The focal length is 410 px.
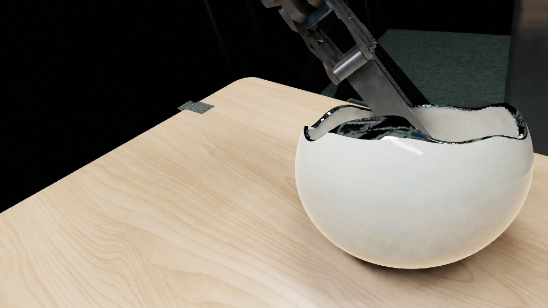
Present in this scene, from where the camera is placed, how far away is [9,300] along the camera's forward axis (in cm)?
32.1

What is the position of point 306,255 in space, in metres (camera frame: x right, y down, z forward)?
(0.023, 0.073, 0.290)

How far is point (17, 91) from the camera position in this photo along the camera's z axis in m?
1.198

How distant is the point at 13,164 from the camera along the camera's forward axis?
1.259 metres

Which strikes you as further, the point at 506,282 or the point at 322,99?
the point at 322,99

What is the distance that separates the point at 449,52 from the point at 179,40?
4.225 ft

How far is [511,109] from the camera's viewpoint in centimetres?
23.4

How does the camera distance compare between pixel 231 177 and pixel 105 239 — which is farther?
pixel 231 177

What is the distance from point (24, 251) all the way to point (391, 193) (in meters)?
0.335

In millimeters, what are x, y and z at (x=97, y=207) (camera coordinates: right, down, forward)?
(-173, 52, 398)

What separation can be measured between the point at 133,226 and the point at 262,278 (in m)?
0.142

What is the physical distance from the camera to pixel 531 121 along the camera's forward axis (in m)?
0.529

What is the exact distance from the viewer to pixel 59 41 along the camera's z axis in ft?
4.135

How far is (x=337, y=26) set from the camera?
1538mm

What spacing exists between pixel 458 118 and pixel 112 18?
4.262 ft

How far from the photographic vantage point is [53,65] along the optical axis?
1273 millimetres

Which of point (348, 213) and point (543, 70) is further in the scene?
point (543, 70)

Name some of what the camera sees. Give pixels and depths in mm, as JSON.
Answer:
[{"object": "white egg shaped bowl", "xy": [448, 218], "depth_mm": 199}]
